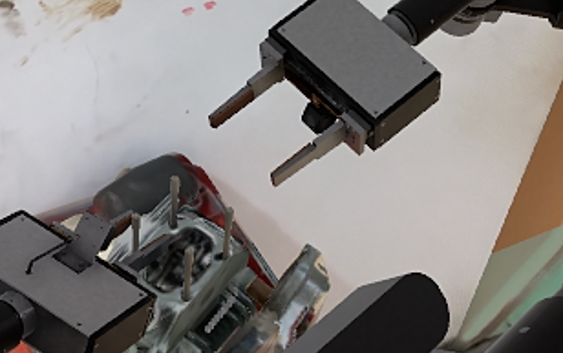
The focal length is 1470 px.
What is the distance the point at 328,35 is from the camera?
1329 mm

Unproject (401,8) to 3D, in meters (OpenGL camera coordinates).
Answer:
(0.110, 0.154, -1.343)

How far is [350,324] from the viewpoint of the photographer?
774 millimetres

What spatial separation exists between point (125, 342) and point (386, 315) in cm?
43.2

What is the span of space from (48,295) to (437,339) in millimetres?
432

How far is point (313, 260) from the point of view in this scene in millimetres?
1437

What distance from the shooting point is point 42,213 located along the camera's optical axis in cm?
157.2

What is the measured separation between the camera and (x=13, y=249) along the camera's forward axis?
1.182m

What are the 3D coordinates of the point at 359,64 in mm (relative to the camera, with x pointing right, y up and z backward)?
(69, 100, -1312)

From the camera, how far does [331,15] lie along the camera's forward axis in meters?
1.341

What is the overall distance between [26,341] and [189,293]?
157 mm

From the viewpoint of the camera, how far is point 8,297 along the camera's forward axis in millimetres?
1139

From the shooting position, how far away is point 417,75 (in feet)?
4.275

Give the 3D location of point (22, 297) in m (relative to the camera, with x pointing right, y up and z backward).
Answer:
(-0.198, -0.092, -1.142)

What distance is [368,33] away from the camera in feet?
4.359

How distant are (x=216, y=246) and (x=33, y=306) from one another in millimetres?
203
